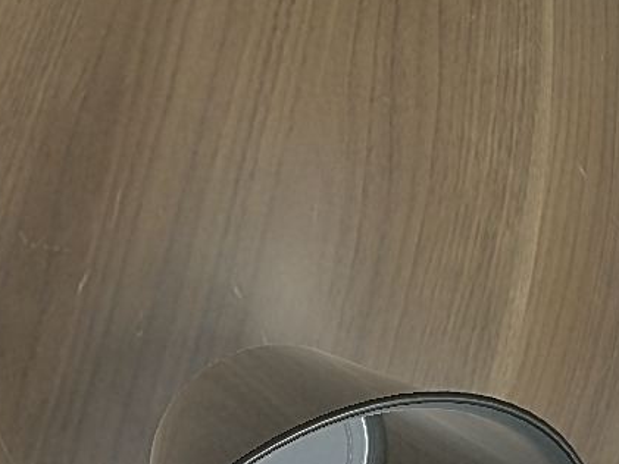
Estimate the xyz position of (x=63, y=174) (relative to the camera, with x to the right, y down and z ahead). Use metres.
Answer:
(-0.084, -0.020, 0.190)

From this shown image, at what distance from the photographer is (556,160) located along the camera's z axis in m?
0.25

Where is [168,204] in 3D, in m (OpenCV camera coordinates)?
(-0.048, -0.009, 0.198)

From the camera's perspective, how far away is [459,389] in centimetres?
22.0

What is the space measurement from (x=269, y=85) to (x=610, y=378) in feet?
0.65

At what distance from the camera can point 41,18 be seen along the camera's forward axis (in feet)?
0.64

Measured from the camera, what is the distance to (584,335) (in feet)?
0.79

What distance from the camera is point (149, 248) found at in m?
0.20

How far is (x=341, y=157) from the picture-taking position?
0.716 feet

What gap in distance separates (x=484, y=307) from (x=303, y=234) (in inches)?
3.13

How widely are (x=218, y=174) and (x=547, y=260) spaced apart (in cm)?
14.2

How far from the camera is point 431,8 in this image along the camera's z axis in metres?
0.24

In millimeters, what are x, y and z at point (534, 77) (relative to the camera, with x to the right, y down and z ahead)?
(104, -66, 250)

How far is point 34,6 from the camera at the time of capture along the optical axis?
0.19 meters

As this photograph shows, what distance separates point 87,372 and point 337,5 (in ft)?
0.55

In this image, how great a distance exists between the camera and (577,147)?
0.25m

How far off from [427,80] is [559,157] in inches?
2.80
